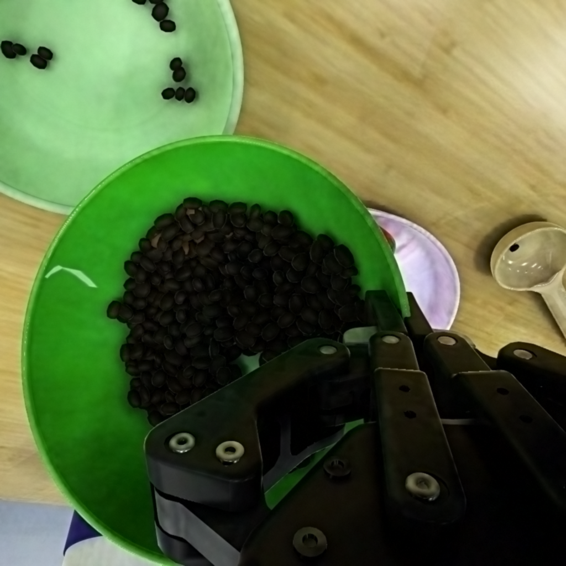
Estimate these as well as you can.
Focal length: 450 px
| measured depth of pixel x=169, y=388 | 22.2 centimeters |
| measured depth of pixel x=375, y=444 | 9.0 centimeters |
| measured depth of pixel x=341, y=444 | 9.1 centimeters |
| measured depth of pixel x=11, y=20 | 23.0 centimeters |
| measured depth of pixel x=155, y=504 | 9.5 centimeters |
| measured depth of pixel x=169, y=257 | 22.3 centimeters |
